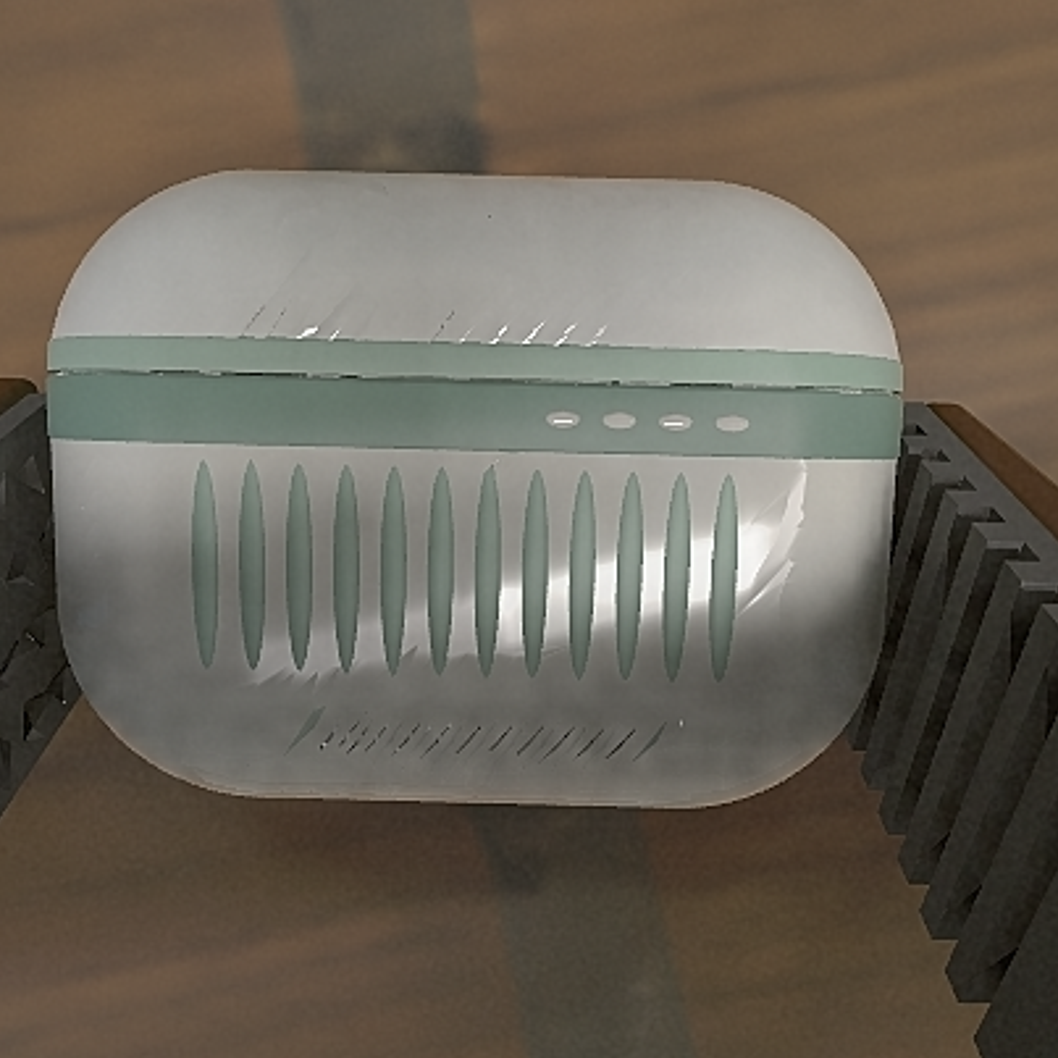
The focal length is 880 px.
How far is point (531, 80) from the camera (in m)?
0.092
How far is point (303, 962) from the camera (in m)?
0.104
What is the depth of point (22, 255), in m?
0.094
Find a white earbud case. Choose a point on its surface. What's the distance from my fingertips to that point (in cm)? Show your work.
Where the fingertips would meet: pixel (479, 527), depth: about 7.2 cm
White earbud case: pixel (676, 458), depth: about 5.5 cm
Ahead = object depth - fingertip depth = 5.5 - 7.2 = -1.7 cm
Right of the fingertips: about 1.3 cm
Down from the fingertips: about -0.4 cm
Total distance = sqrt(ahead^2 + right^2 + down^2) = sqrt((-1.7)^2 + 1.3^2 + (-0.4)^2) = 2.2 cm
